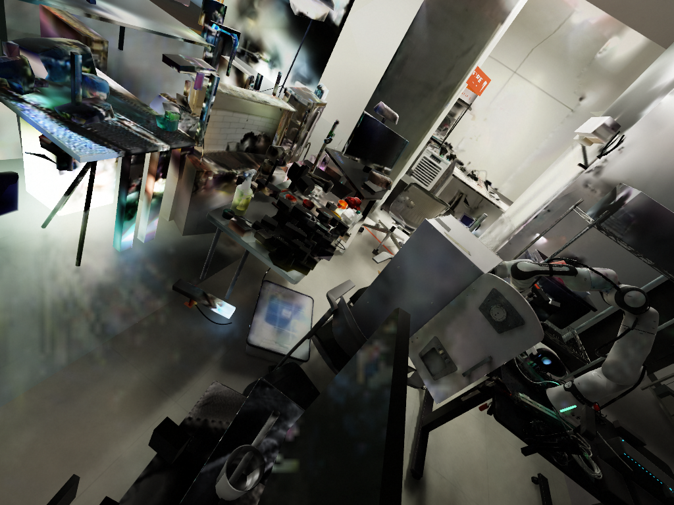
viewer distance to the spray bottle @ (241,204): 162 centimetres
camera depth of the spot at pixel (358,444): 28 centimetres
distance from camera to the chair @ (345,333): 138 centimetres
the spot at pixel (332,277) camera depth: 268 centimetres
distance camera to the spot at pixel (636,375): 123 centimetres
